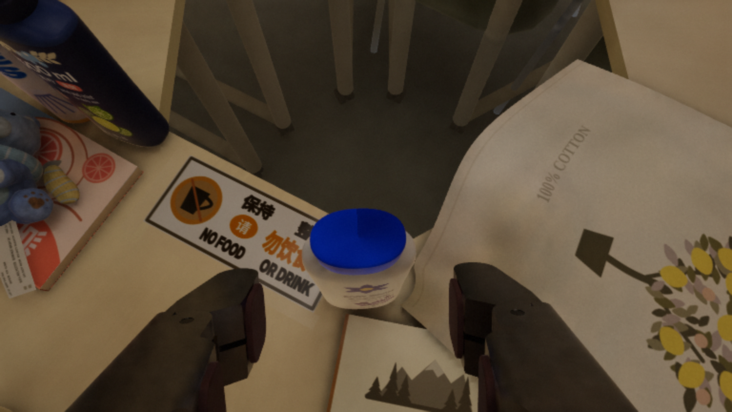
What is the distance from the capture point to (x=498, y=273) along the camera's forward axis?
197 mm

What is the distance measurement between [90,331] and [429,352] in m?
0.321

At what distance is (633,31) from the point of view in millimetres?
518

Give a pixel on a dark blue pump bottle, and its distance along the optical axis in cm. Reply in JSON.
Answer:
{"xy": [85, 71], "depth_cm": 34.2}

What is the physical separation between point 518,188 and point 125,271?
15.90 inches

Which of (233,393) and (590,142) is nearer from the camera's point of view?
(233,393)

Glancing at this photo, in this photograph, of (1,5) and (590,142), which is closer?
(1,5)

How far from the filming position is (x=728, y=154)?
454 mm

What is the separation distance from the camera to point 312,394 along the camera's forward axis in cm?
38.7

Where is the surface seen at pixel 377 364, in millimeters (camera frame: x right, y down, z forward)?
(11, 143, 384)

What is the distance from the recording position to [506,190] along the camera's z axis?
43.6 centimetres

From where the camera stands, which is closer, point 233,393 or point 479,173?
point 233,393

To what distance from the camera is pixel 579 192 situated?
44.1 cm

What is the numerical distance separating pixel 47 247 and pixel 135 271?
87mm

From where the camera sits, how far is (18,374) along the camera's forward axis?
0.393m

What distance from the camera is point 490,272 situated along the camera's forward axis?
0.198 metres

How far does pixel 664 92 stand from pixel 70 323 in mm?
676

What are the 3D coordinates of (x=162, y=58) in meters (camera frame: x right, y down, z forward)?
(-0.241, -0.175, 0.505)
